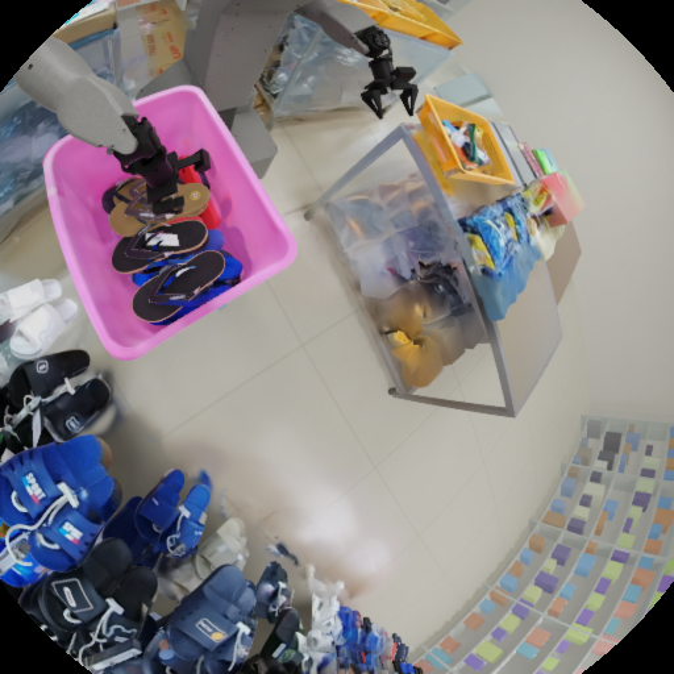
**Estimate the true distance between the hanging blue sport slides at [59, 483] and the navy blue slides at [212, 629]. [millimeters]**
381 millimeters

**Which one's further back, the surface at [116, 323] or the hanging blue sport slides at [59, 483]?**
The surface at [116, 323]

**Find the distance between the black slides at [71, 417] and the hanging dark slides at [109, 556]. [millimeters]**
319 millimeters

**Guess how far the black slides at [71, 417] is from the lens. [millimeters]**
436 millimeters

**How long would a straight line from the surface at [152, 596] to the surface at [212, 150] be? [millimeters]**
974 millimeters

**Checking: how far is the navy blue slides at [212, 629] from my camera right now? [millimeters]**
296 millimeters

